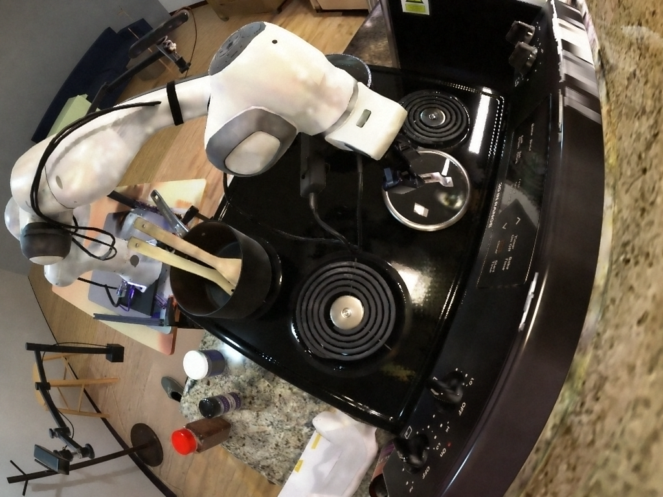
the wooden spoon at (x=228, y=264) ↔ the stove knob at (x=410, y=452) distance (centimeters): 44
depth reading for the stove knob at (x=410, y=452) (centimeters): 23
point (x=302, y=296) depth (from camera) (centimeters): 54
